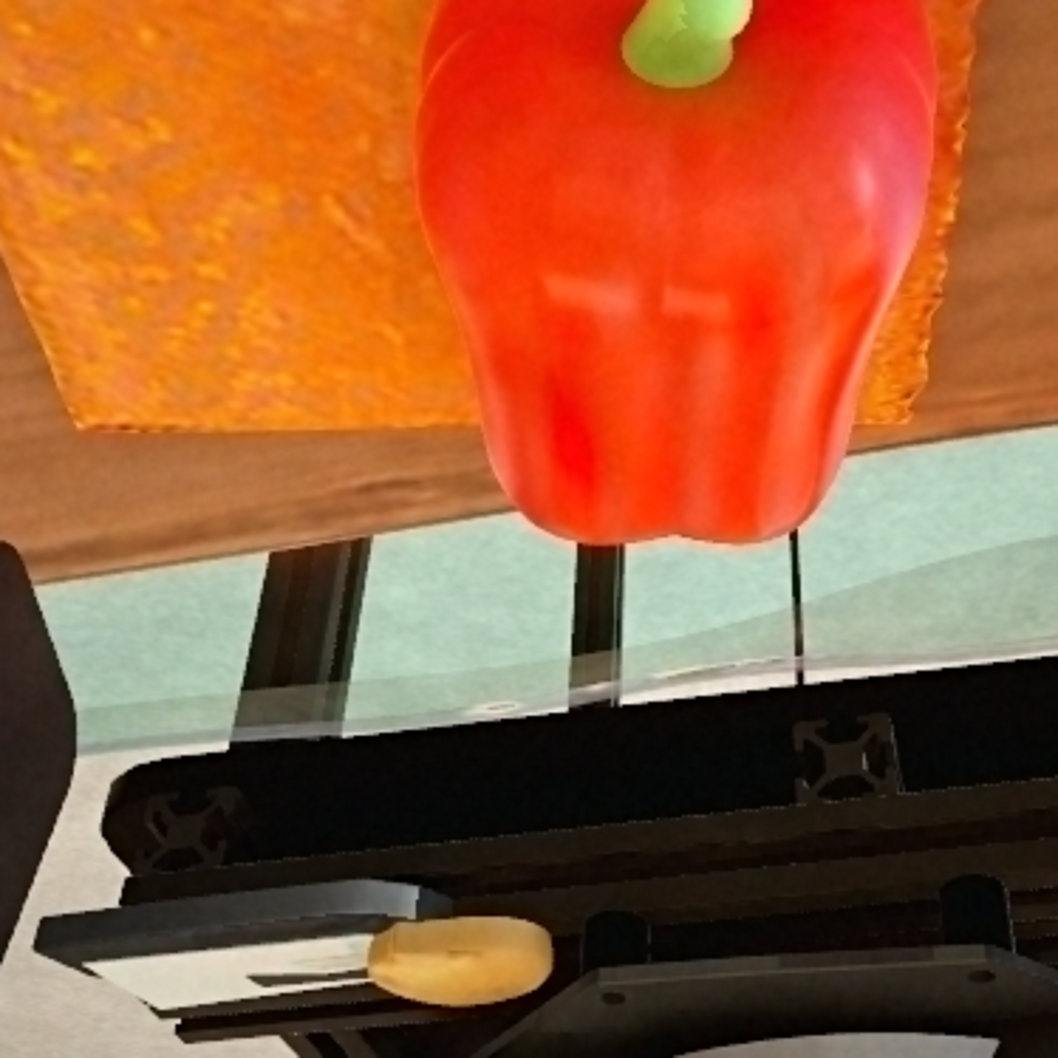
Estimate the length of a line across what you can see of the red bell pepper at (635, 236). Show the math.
Physical size ≈ 4.3 cm
Opposite edges: (424, 236), (919, 236)
Size in pixels = 919 - 424 = 495 px
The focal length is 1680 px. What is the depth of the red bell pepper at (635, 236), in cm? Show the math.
Distance from the camera = focal length · physical size / size in pixels = 1680 · 4.3 / 495 = 14.6 cm
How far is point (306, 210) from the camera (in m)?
0.190
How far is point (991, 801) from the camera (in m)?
0.324
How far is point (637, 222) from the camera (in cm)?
13.8
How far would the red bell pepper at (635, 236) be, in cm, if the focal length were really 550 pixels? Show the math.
Distance from the camera = focal length · physical size / size in pixels = 550 · 4.3 / 495 = 4.8 cm
